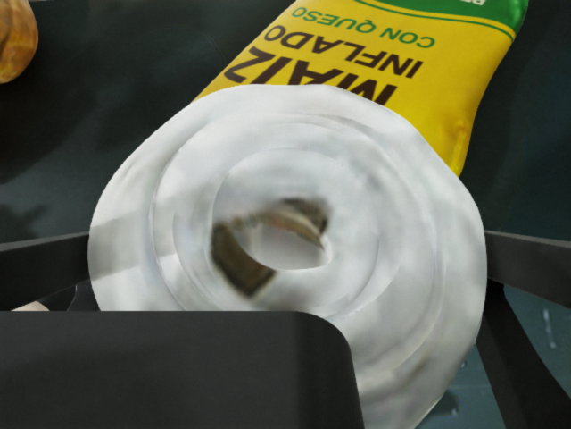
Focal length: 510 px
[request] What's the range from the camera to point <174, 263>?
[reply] 4.1 inches
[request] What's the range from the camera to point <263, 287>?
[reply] 4.1 inches
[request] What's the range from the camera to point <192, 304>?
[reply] 4.0 inches
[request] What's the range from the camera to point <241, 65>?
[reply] 18.7 inches
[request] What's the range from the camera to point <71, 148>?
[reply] 21.4 inches
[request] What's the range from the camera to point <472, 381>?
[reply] 16.5 inches
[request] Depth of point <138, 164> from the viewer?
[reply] 4.6 inches
